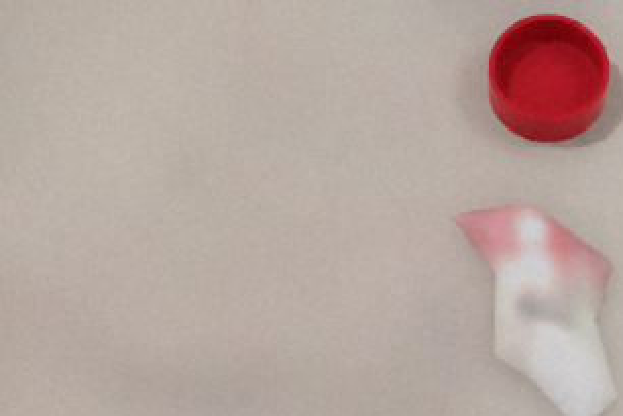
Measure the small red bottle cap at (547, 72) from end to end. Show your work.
Physical size ~ 3.0 cm
Edge pixels: (547, 14), (547, 142)
Size in the image = 142 - 14 = 128 px
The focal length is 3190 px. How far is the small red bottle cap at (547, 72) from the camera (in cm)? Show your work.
Distance = focal length * physical size / size in the image = 3190 * 3.0 / 128 = 74.8 cm
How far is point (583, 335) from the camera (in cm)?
71.3
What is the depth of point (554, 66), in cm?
74.4
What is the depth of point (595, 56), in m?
0.74
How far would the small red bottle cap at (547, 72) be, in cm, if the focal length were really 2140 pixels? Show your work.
Distance = focal length * physical size / size in the image = 2140 * 3.0 / 128 = 50.2 cm
